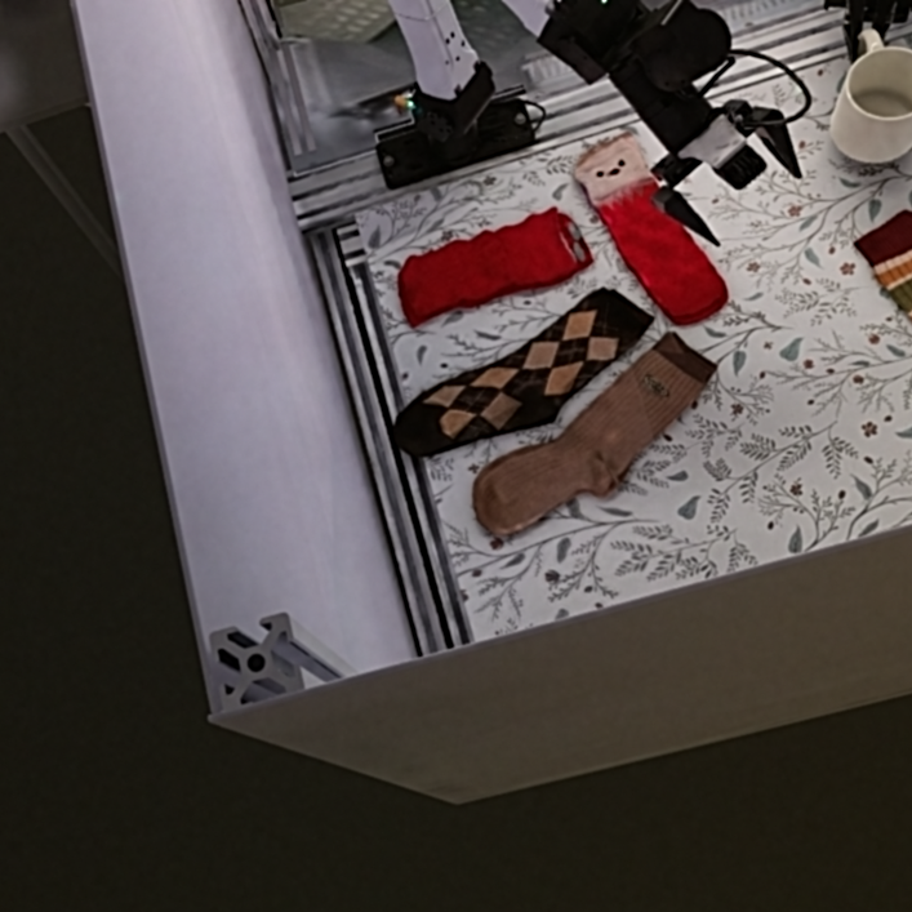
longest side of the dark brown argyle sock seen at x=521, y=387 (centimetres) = 34
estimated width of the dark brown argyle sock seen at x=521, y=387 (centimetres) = 10
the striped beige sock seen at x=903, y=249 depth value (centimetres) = 132
